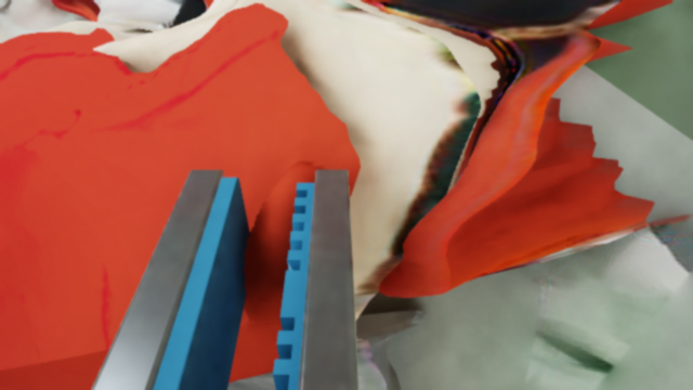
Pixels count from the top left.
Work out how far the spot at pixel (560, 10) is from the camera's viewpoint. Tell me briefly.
I'd say 138 mm.
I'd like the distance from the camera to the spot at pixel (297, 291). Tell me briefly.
The depth is 64 mm.
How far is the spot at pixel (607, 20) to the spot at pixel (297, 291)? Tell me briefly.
Around 160 mm, point to point.
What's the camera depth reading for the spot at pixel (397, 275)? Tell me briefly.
Around 123 mm.
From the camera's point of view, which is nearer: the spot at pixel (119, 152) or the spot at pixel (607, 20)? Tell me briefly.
The spot at pixel (119, 152) is closest.
